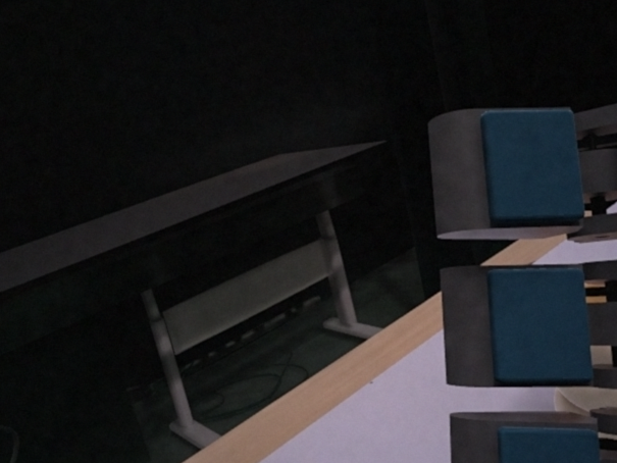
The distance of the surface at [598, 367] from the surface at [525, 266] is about 29mm.
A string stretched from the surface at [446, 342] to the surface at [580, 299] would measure 27mm.
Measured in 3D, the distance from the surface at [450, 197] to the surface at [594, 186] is 32mm.
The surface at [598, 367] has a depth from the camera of 128mm.
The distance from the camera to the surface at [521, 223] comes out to 116mm.
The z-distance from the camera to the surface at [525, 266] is 121mm.
